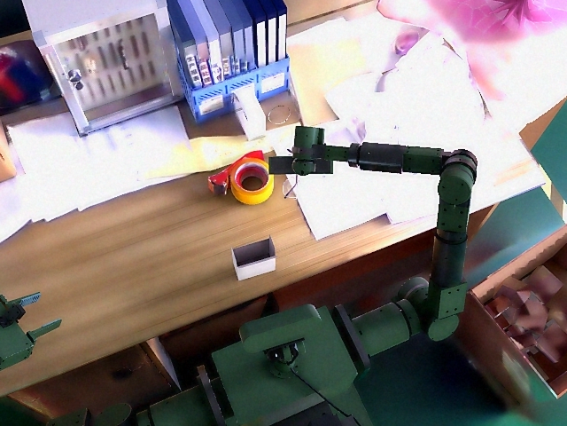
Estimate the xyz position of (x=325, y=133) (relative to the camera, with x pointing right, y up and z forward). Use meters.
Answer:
(0.117, 0.220, 1.776)

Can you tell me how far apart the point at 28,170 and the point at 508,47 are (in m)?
1.351

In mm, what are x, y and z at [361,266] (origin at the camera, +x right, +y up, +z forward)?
(267, -182, 2172)

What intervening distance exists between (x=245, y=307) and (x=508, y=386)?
97.5 cm

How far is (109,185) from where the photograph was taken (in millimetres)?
1698

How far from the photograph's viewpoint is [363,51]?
1908 mm

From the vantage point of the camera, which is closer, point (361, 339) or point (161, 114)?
point (361, 339)

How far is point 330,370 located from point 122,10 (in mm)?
925

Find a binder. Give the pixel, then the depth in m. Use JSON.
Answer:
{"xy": [226, 43], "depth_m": 1.586}

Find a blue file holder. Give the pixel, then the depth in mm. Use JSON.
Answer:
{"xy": [276, 72], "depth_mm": 1746}

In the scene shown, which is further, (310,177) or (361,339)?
(310,177)

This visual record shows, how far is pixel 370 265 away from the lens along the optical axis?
2174 mm

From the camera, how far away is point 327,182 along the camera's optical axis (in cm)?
171.4

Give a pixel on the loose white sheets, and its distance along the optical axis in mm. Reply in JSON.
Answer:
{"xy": [34, 189], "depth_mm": 1688}

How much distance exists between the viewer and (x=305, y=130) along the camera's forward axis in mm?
1360

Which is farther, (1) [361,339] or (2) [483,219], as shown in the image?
(2) [483,219]

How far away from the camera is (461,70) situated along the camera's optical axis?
72.13 inches

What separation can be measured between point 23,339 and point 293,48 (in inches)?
43.85

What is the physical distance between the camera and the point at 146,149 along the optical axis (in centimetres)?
174.7

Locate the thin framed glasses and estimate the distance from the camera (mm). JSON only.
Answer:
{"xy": [293, 192], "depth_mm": 1662}

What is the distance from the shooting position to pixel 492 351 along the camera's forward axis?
6.996 ft
